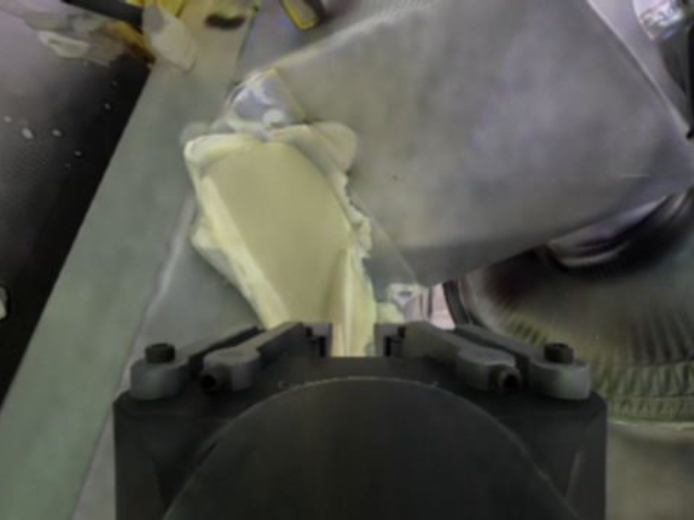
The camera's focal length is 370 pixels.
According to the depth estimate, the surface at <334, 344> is 20.5cm from the camera.
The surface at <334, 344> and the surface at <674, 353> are 17.6cm apart.
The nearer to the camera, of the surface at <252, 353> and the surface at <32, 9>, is the surface at <252, 353>.
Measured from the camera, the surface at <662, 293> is 20.2cm away.
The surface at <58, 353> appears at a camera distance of 15.1cm.
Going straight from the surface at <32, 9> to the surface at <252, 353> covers 26.3cm.
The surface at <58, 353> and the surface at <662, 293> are 29.3cm apart.
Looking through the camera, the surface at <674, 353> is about 19.2cm away.
